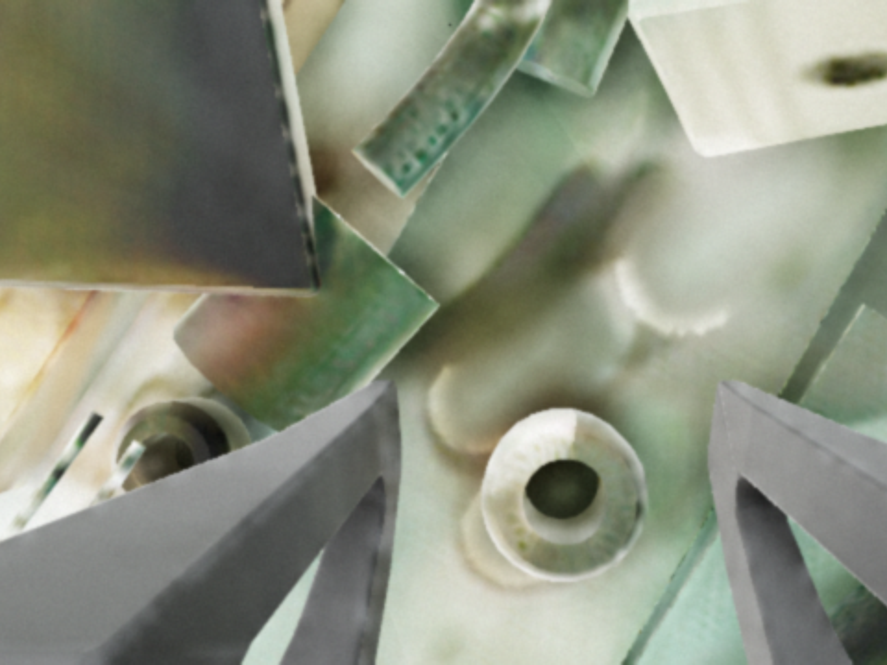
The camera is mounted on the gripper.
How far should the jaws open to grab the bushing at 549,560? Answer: Just about 2.4 cm.
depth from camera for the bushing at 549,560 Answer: Close to 11.3 cm.
